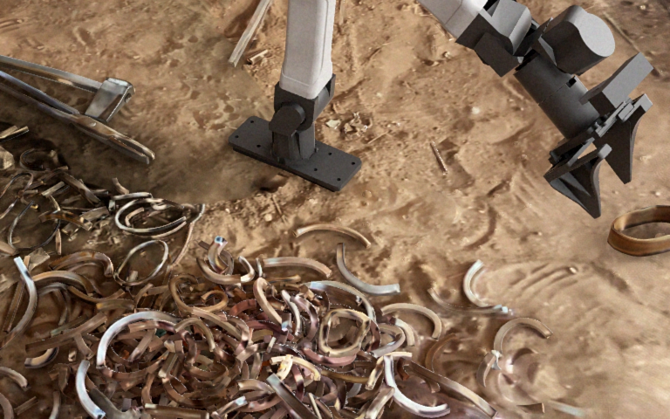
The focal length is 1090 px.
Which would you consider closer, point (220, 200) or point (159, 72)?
point (220, 200)

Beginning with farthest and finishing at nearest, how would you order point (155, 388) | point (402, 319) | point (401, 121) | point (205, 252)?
point (401, 121)
point (205, 252)
point (402, 319)
point (155, 388)

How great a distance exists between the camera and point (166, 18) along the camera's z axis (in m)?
1.880

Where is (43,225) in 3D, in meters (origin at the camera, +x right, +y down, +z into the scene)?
(-0.410, 0.023, 1.534)

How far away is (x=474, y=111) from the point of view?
1698 mm

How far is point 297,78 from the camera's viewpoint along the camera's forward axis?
1475mm

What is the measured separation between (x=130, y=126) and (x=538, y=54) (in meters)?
0.685

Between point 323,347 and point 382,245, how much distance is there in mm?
250

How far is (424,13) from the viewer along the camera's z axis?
1888 mm

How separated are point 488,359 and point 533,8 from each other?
77.7 centimetres

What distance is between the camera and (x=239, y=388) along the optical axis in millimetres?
1217

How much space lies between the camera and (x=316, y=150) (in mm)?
1609

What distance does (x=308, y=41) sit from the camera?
142.9 cm

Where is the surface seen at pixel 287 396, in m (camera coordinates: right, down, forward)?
(-0.053, 0.207, 1.207)

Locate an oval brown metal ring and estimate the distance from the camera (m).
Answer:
[646,217], 1.499 m

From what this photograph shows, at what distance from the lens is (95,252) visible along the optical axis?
1483mm

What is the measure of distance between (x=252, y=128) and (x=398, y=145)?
22.2cm

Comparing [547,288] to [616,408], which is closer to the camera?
[616,408]
